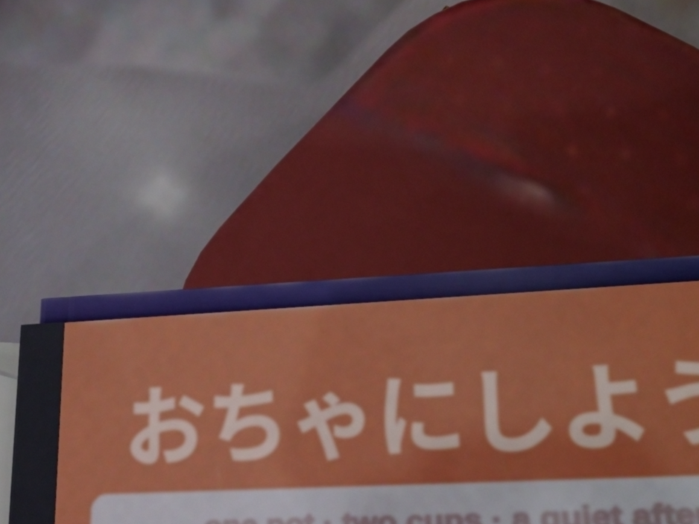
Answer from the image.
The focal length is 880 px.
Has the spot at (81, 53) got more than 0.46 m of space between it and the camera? yes
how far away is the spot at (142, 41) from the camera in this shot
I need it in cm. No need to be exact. I'd say 109 cm.
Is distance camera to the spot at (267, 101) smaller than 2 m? yes
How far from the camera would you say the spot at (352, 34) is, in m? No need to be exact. Estimated at 1.04 m.
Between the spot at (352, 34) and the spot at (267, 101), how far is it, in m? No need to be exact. About 0.13 m.
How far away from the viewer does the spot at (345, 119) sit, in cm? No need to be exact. I'd say 55 cm.
